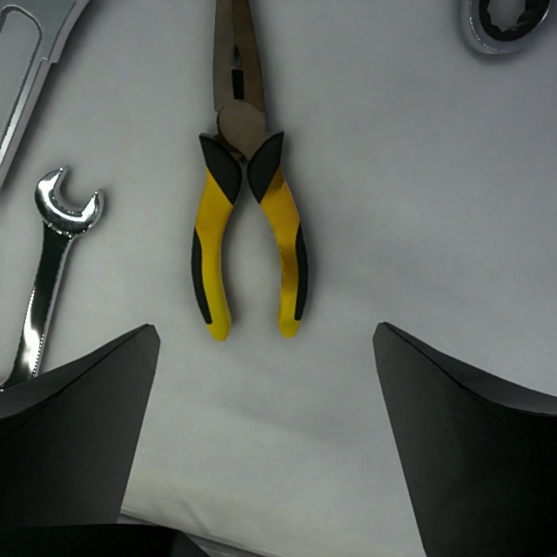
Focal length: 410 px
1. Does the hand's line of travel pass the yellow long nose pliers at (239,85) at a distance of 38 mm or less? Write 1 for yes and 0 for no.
0
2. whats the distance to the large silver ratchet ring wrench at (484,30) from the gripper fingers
approx. 140 mm
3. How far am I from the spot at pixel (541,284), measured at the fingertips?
approx. 169 mm
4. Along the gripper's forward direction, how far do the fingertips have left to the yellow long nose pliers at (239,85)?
approx. 82 mm
